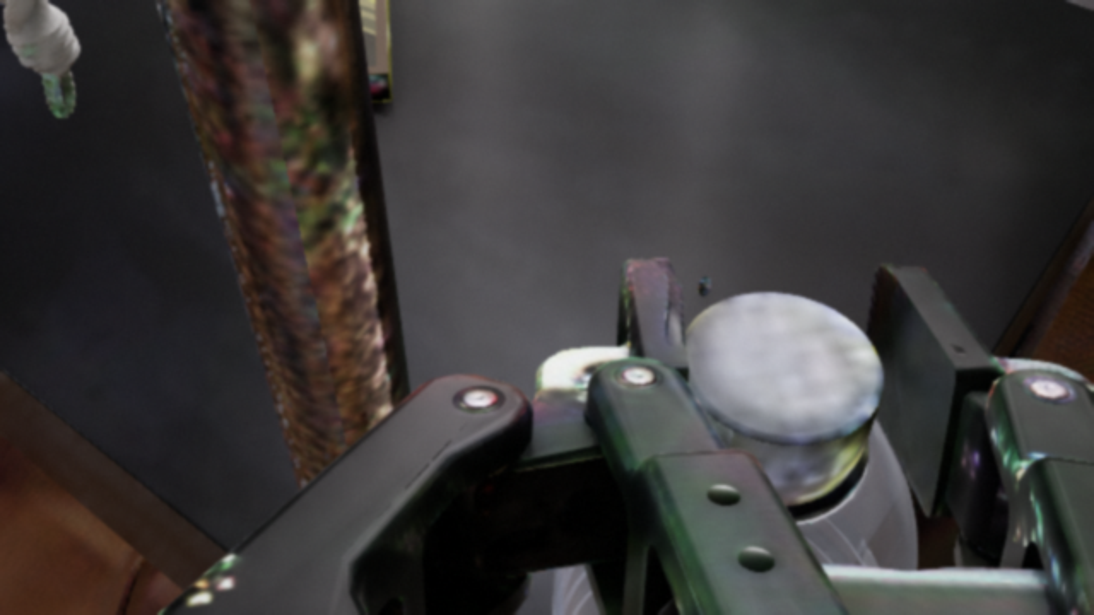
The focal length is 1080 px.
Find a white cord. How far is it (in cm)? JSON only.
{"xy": [52, 41], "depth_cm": 29.5}
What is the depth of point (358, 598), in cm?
9.2
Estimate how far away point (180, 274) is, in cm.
49.9
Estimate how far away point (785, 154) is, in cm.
55.8
